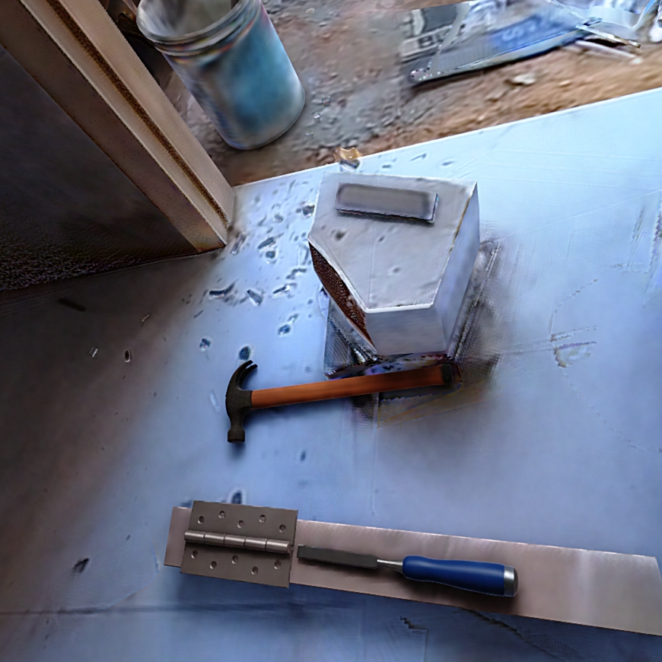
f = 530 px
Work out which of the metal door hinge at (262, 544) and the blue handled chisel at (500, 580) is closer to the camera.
The blue handled chisel
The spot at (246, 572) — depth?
54.6 centimeters
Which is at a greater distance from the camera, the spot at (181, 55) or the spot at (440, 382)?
The spot at (181, 55)
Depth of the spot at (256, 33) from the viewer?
77.8 centimeters
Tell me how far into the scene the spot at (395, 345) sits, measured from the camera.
59.4 centimeters
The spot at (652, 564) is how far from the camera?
45.1 centimeters
